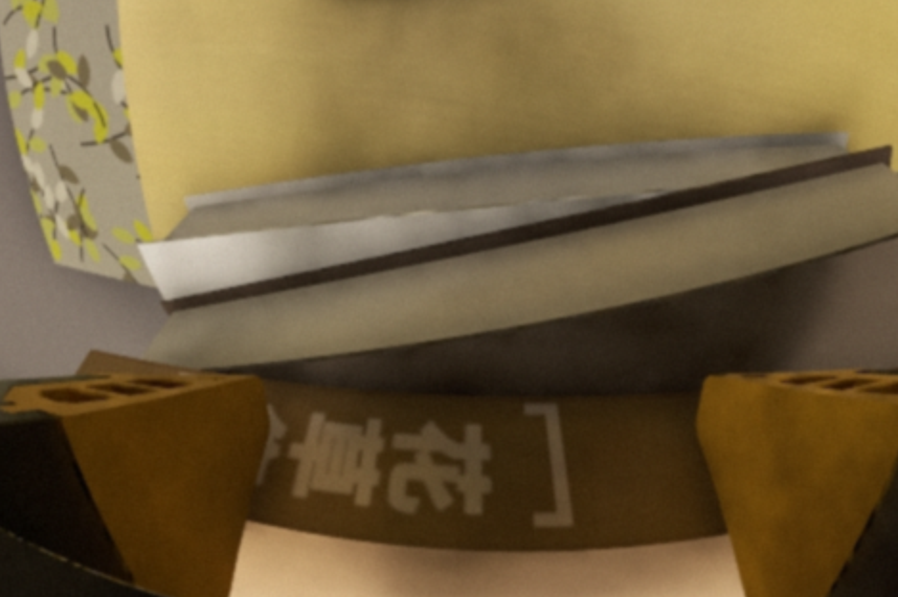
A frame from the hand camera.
[request] What translation, sideways and vertical only, points the jaws at the grey-brown book near column 498, row 331? Roughly is fine.
[reply] right by 0 cm, then up by 2 cm
[request] Is the white book near column 297, row 243 to the gripper's left or to its right?
A) right B) left
[reply] B)
[request] How far ahead, along the approach direction, is the white book near column 297, row 243 from the gripper fingers?
A) 21 cm B) 5 cm C) 3 cm D) 10 cm
[reply] B)
